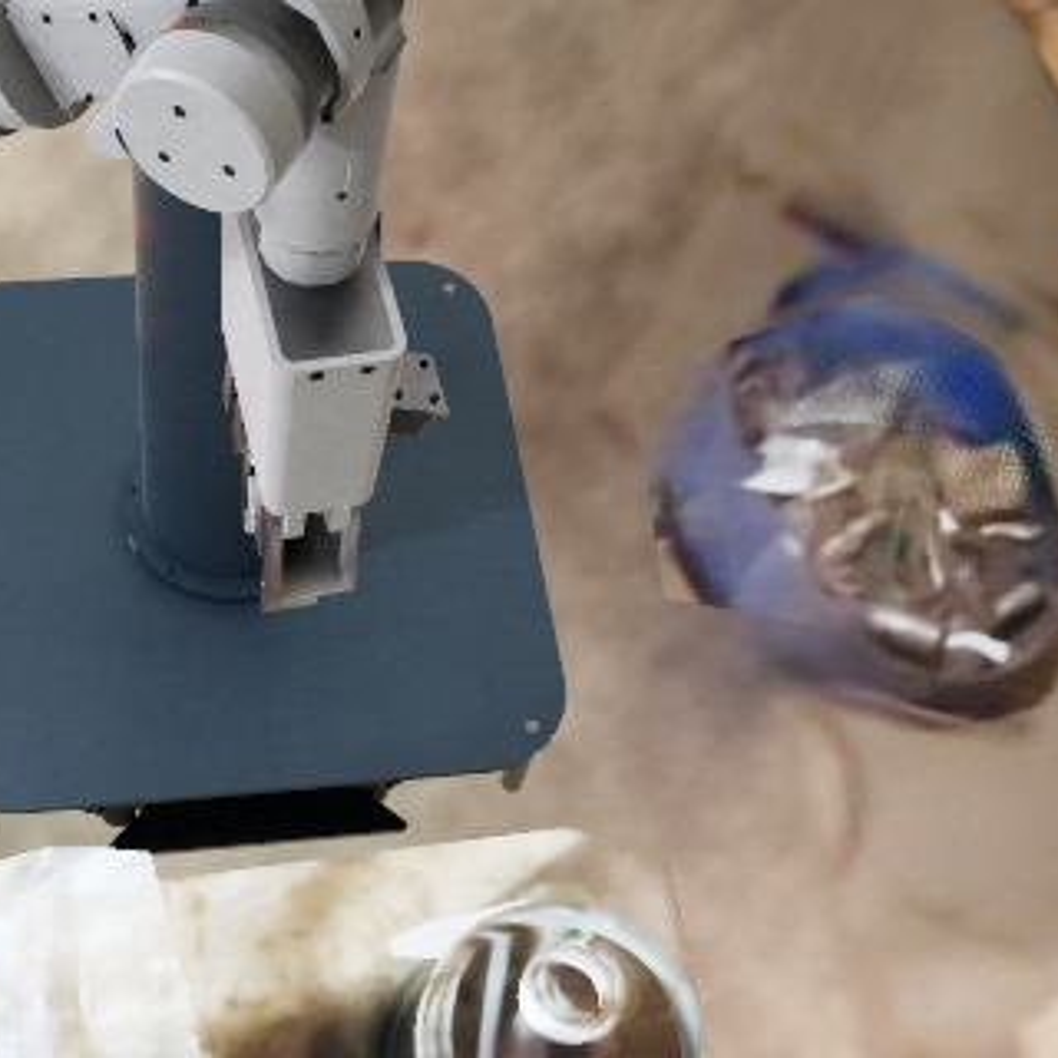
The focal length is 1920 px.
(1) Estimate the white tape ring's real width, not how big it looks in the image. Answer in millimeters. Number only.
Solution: 44
